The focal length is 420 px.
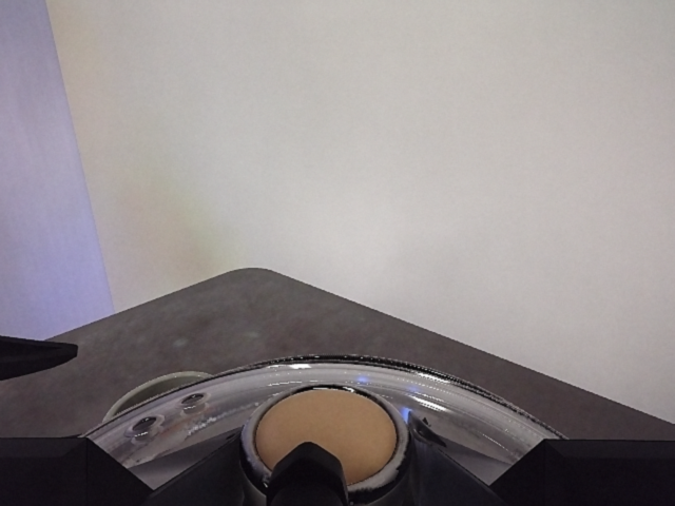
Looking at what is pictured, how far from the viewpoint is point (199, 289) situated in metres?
0.637

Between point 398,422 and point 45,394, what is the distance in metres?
0.443

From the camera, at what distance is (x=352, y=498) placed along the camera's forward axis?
0.091 m

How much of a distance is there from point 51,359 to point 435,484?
0.197 metres

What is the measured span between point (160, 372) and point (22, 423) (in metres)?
0.122

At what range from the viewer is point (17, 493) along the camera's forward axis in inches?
2.02

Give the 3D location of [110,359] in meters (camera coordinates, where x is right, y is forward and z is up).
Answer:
(-0.255, 0.472, -0.120)

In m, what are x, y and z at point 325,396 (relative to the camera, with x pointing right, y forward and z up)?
(-0.004, 0.121, -0.042)

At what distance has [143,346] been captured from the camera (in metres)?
0.497

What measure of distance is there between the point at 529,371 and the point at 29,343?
17.41 inches

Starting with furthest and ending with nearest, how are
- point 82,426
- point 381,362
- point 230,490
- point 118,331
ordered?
1. point 118,331
2. point 82,426
3. point 381,362
4. point 230,490

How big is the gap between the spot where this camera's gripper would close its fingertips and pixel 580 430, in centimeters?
34.5

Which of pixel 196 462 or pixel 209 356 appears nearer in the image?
pixel 196 462

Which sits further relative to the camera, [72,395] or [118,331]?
[118,331]

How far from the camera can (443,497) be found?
0.090 metres

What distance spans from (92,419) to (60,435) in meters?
0.026

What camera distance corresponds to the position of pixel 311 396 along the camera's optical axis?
0.122m

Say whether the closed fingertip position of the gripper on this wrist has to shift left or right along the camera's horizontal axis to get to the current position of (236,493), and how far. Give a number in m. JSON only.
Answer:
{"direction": "left", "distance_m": 0.023}

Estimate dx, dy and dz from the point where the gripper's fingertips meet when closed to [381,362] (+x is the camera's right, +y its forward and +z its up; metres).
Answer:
(0.029, 0.120, -0.006)

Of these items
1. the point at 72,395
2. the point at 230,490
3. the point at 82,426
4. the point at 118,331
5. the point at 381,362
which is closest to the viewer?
the point at 230,490

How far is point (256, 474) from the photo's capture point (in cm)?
9.7

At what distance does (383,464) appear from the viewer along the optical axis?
0.329ft

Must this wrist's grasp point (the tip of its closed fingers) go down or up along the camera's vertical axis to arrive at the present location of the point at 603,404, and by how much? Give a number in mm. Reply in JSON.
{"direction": "down", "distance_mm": 88}

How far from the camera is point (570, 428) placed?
0.377 meters

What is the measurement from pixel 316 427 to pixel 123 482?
0.173 ft

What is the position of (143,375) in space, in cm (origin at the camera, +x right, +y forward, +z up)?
(-20.5, 44.6, -13.0)

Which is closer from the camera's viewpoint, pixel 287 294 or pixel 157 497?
pixel 157 497
